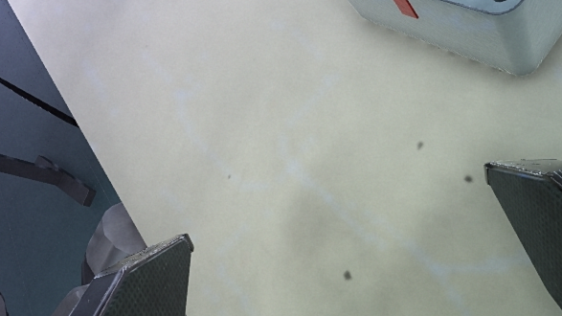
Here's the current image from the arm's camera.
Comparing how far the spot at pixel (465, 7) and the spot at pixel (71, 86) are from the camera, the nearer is the spot at pixel (465, 7).
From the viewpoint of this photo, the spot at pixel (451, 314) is 129 millimetres away.
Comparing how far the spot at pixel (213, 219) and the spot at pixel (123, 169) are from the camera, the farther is the spot at pixel (123, 169).
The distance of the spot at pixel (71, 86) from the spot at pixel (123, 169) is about 126 millimetres.
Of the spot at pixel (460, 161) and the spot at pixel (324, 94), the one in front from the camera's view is the spot at pixel (460, 161).
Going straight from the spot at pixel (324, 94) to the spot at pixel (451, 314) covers 100 millimetres.
